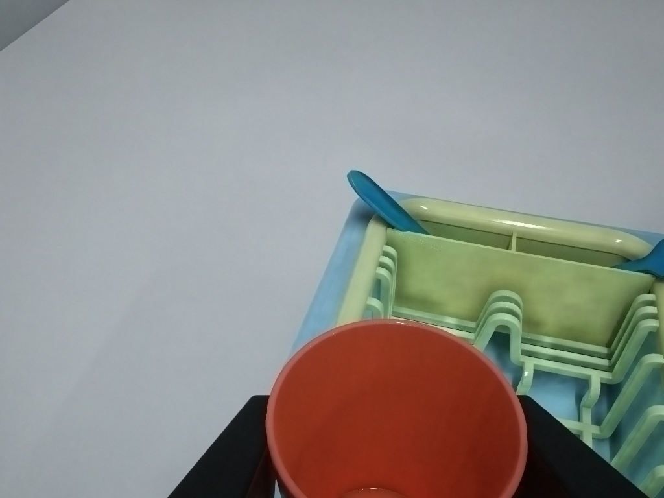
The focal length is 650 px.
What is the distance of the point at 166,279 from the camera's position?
17.10 inches

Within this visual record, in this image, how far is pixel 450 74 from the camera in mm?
634

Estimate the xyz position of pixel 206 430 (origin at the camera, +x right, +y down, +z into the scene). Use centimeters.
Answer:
(-6.8, 9.8, 35.2)

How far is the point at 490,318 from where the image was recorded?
29.7 cm

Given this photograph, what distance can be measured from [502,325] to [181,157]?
1.037ft

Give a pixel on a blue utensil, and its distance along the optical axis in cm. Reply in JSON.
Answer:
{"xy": [400, 222], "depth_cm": 31.0}

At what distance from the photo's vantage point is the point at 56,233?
1.536 feet

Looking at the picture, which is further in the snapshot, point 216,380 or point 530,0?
point 530,0

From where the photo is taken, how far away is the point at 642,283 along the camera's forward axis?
0.960 ft

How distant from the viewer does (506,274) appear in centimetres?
30.8

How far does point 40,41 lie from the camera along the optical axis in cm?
68.8

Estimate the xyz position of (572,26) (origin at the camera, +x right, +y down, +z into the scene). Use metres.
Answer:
(0.262, -0.242, 0.711)

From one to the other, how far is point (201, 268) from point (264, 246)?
0.152ft

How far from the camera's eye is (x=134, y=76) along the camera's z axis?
633 mm

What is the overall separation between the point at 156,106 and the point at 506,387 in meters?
0.543

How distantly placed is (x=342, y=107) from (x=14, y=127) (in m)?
0.288

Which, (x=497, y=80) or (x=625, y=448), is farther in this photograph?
(x=497, y=80)

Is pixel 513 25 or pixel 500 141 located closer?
pixel 500 141
